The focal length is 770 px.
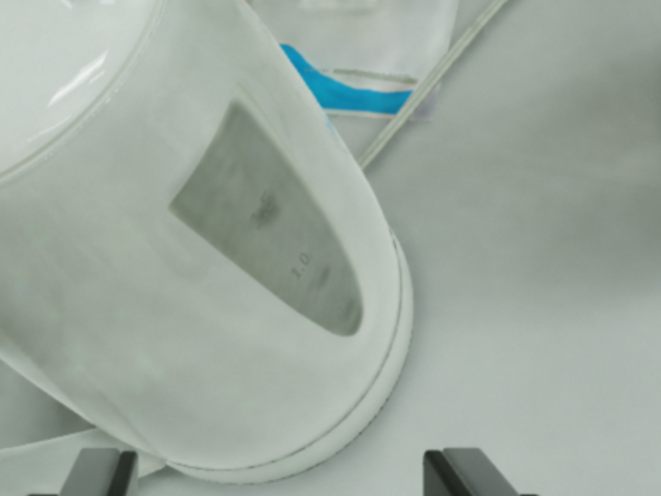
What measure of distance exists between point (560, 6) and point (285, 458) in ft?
0.907

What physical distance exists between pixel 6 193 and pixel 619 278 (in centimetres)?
27.4

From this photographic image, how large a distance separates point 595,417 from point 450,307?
0.239 ft

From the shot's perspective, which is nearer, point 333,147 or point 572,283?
point 333,147

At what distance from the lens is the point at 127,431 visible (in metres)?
0.281

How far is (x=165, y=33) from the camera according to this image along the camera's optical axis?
0.588 feet

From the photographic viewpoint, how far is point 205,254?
20.7 cm

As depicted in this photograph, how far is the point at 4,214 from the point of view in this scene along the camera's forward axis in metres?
0.173

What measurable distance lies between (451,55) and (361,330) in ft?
0.624

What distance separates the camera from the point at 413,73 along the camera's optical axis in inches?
16.63

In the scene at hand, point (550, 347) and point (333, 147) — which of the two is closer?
point (333, 147)

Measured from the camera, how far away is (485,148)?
39.8 centimetres

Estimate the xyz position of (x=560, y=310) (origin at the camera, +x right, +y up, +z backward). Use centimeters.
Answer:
(9.9, -2.6, -35.7)

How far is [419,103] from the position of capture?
0.412m

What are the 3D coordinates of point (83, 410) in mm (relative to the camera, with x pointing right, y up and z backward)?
(-86, -56, -267)

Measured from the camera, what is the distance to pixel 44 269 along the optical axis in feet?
0.614
